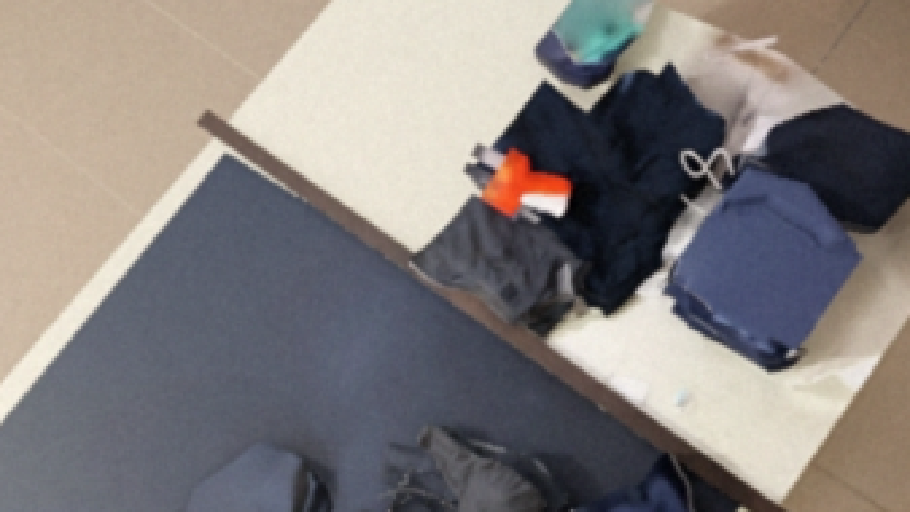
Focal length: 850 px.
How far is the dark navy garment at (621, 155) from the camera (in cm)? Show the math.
Real size ~ 36.4 cm
Endpoints: (546, 227), (691, 89)
Size in the image = sqrt((691 - 546)**2 + (227 - 89)**2) = 200 px
Depth = focal length * real size / size in the image = 850 * 36.4 / 200 = 154.7 cm
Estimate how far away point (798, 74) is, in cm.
159.0
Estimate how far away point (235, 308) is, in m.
1.600
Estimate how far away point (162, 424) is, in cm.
155.9
